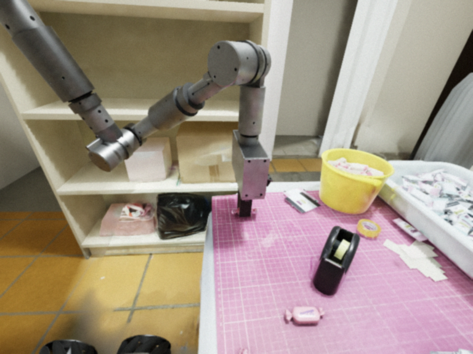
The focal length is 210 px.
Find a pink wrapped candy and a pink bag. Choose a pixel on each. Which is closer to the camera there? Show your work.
Pink wrapped candy: at (307, 314), depth ~ 30.8 cm
Pink bag: at (122, 220), depth ~ 116.7 cm
Comparison: 30.8 < 116.7
Closer to the camera: pink wrapped candy
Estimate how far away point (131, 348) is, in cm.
71.2
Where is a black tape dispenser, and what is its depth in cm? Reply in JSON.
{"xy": [324, 279], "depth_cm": 34.0}
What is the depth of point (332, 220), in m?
0.50
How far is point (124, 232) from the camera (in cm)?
120.5
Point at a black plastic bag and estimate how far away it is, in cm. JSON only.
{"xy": [170, 209], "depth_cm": 112.2}
